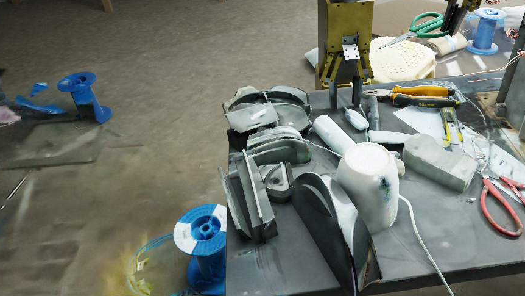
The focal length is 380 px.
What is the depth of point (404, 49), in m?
1.738
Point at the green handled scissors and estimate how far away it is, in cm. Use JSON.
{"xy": [415, 30], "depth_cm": 90.3}
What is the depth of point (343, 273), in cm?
48.7
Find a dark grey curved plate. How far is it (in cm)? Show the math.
Pixel: (335, 208)
Opposite edges: (304, 173), (370, 283)
Size in pixels = sqrt((370 - 304)**2 + (283 - 173)**2) = 128 px
Actual size ~ 17.4 cm
Distance = focal length * actual size / size in pixels = 380 * 17.4 / 128 = 51.7 cm
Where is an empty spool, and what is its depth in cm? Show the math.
Pixel: (83, 90)
Opposite edges: (73, 73), (97, 126)
Size in pixels = sqrt((97 - 73)**2 + (126 - 73)**2) = 58 px
Actual size ~ 34.7 cm
Distance = focal length * actual size / size in pixels = 380 * 34.7 / 58 = 227.3 cm
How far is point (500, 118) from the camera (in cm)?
76.2
